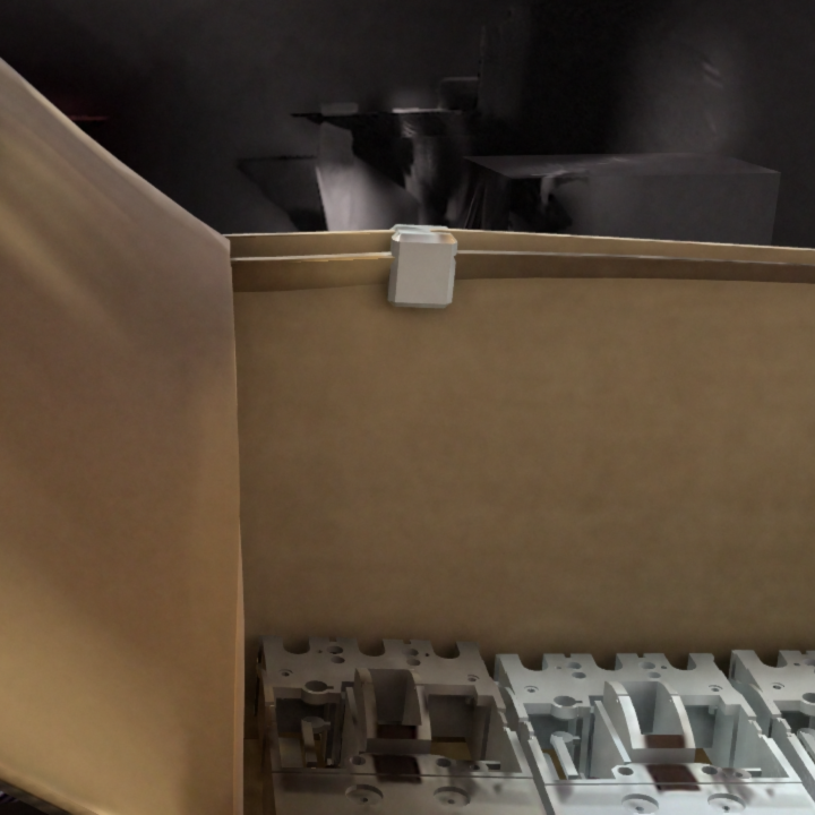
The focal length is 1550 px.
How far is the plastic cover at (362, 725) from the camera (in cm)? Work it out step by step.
Real span ~ 7.6 cm
Edges: (258, 725), (506, 725)
Apparent span = 506 - 258 = 248 px
Distance = focal length * real span / apparent span = 1550 * 7.6 / 248 = 47.5 cm
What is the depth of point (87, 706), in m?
0.20
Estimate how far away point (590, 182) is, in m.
1.28
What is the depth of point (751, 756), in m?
0.48
